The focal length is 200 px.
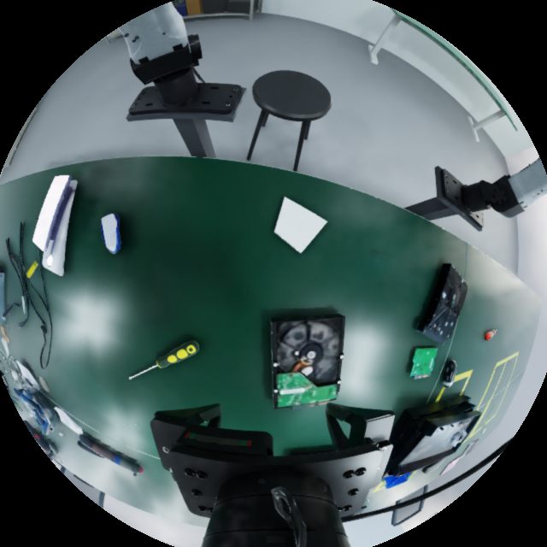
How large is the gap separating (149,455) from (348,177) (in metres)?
1.466

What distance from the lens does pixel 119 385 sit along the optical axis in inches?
9.67

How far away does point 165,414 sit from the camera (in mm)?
86

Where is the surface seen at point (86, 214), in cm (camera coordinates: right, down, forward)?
(-32.3, -10.1, 22.9)

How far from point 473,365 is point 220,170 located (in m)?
0.826

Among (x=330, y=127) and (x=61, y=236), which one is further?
(x=330, y=127)

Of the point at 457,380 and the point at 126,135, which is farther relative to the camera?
the point at 126,135

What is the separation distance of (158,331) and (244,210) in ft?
0.703

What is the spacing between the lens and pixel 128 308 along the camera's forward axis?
0.808 ft

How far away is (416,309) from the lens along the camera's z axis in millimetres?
300

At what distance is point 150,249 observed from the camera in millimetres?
248

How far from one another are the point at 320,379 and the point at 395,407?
240 millimetres

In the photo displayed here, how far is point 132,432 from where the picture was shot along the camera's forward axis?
0.817ft

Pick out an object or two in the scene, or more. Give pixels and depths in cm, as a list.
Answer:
- black tray (431,427): 22.4 cm
- stool (268,93): 53.1 cm
- white slab (303,229): 26.4 cm
- hard drive (322,337): 25.5 cm

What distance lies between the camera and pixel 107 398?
0.242 meters

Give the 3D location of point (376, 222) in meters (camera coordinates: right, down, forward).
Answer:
(0.164, -0.081, 0.284)

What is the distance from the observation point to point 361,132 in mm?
1054

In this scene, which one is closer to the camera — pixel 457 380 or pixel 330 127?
pixel 457 380
